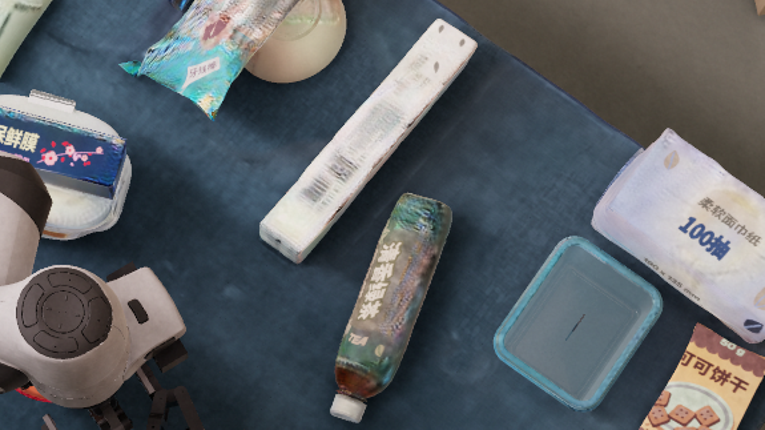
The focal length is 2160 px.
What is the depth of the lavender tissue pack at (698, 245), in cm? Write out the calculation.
Actual span ~ 11.7 cm
Opposite edges: (670, 283), (744, 183)
Span in pixels = sqrt((744 - 670)**2 + (283 - 183)**2) = 124 px
Distance from the camera = focal length * actual span / span in pixels = 2160 * 11.7 / 124 = 203.8 cm
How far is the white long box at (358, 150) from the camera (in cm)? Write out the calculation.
Actual span ~ 27.6 cm
Opposite edges: (275, 248), (460, 32)
Span in pixels = sqrt((460 - 275)**2 + (248 - 32)**2) = 284 px
Distance from the camera = focal length * actual span / span in pixels = 2160 * 27.6 / 284 = 209.9 cm
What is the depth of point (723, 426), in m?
2.04
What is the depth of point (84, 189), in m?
1.98
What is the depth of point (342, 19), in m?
2.14
